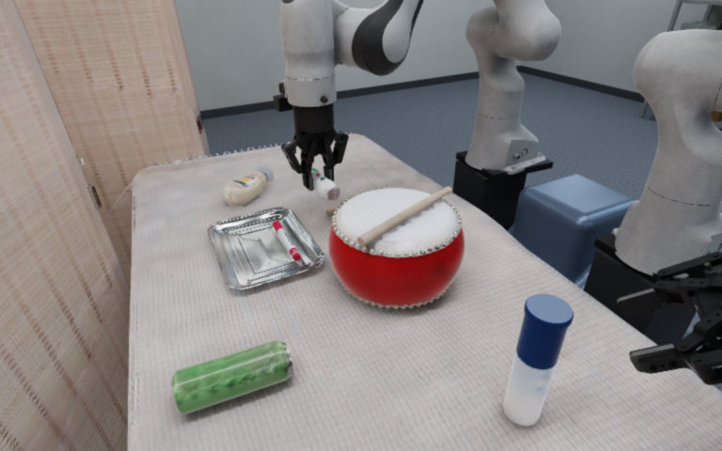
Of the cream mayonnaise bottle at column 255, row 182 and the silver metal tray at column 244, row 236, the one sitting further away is the cream mayonnaise bottle.
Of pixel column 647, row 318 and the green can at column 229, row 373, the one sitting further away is pixel column 647, row 318.
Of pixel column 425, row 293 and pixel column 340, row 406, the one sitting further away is pixel column 425, row 293.
